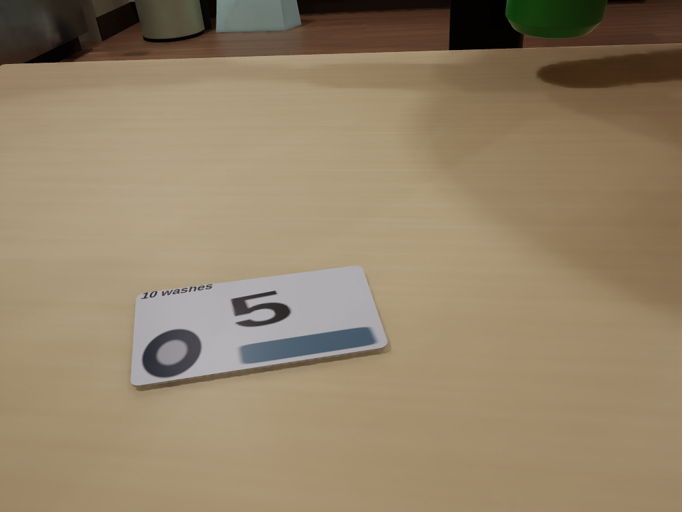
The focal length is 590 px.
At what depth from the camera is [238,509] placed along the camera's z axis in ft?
0.48

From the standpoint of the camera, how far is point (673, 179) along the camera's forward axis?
0.28 metres

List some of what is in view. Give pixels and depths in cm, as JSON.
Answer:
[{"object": "white card", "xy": [332, 323], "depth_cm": 20.2}]

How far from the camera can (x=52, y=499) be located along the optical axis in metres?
0.15

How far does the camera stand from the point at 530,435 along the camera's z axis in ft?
0.53

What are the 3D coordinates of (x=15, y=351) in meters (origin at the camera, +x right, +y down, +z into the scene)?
(-0.112, 0.033, 0.204)

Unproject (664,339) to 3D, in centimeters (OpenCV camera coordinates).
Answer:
(10.2, 2.6, 18.8)

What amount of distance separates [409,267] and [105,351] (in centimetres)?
11.4

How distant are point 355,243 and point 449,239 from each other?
1.53 inches

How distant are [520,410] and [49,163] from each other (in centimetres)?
29.8

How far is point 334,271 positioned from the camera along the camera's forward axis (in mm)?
228

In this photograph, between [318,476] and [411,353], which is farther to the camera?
[411,353]

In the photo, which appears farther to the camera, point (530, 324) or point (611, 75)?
point (611, 75)

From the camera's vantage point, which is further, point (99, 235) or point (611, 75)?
point (611, 75)

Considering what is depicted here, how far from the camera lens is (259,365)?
0.613ft

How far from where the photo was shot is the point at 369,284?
0.732 ft

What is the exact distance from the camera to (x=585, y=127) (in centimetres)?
33.6

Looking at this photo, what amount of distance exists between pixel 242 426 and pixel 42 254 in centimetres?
14.4
